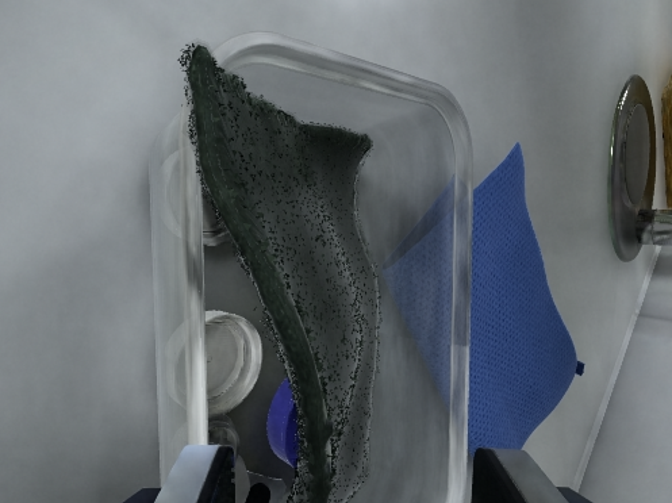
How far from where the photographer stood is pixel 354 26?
0.19 meters

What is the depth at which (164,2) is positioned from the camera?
0.13 metres

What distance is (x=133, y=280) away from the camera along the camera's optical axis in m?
0.13

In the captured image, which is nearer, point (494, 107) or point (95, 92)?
point (95, 92)

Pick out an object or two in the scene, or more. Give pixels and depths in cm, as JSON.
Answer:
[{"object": "dark green cloth", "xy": [323, 254], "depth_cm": 11.1}]

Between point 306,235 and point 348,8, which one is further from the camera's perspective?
point 348,8

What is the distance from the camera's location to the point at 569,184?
40.6 cm

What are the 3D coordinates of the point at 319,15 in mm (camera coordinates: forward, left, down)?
(179, 7, -95)

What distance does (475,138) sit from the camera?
0.912 feet

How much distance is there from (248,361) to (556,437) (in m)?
0.38

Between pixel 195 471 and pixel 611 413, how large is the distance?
23.14 inches

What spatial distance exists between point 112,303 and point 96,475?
5.0 centimetres

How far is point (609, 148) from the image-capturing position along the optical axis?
1.594 feet

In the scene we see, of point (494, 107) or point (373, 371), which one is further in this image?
point (494, 107)

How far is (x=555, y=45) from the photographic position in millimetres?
359

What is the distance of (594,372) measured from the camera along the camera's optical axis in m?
0.50

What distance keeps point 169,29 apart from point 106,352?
0.323 feet

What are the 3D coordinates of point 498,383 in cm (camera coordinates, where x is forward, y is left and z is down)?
(28.2, -9.8, 7.9)
